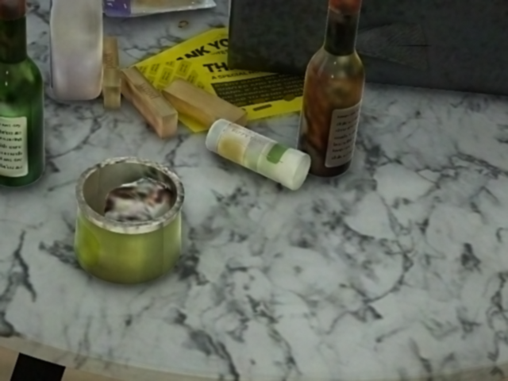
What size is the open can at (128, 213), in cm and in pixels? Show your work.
Actual span ≈ 9.9 cm
Opposite edges: (127, 284), (130, 157)
Apparent span = sqrt((130 - 127)^2 + (284 - 157)^2) = 127 px
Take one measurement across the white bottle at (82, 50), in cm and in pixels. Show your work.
Actual span ≈ 4.4 cm
Opposite edges: (50, 50), (102, 50)
Apparent span = 102 - 50 = 52 px
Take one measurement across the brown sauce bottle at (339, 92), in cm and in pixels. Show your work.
Actual span ≈ 4.8 cm
Opposite edges: (304, 88), (362, 96)
Apparent span = sqrt((362 - 304)^2 + (96 - 88)^2) = 59 px
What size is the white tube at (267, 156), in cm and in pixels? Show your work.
Actual span ≈ 7.9 cm
Opposite edges: (222, 134), (307, 175)
Apparent span = sqrt((307 - 222)^2 + (175 - 134)^2) = 94 px
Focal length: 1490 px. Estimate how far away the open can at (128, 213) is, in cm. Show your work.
Distance = focal length * actual span / apparent span = 1490 * 9.9 / 127 = 116.1 cm
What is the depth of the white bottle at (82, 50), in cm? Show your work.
Distance = focal length * actual span / apparent span = 1490 * 4.4 / 52 = 126.1 cm
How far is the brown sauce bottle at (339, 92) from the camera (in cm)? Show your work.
Distance = focal length * actual span / apparent span = 1490 * 4.8 / 59 = 121.2 cm
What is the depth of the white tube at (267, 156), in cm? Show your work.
Distance = focal length * actual span / apparent span = 1490 * 7.9 / 94 = 125.2 cm
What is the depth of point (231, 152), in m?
1.247
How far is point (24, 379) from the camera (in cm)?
158.3
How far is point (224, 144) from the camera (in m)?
1.249
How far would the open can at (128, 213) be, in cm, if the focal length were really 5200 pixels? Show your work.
Distance = focal length * actual span / apparent span = 5200 * 9.9 / 127 = 405.4 cm
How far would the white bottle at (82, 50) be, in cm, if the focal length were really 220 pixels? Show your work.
Distance = focal length * actual span / apparent span = 220 * 4.4 / 52 = 18.6 cm
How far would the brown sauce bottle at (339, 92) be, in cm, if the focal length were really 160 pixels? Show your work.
Distance = focal length * actual span / apparent span = 160 * 4.8 / 59 = 13.0 cm
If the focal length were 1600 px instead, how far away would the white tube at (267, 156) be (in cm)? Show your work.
Distance = focal length * actual span / apparent span = 1600 * 7.9 / 94 = 134.5 cm
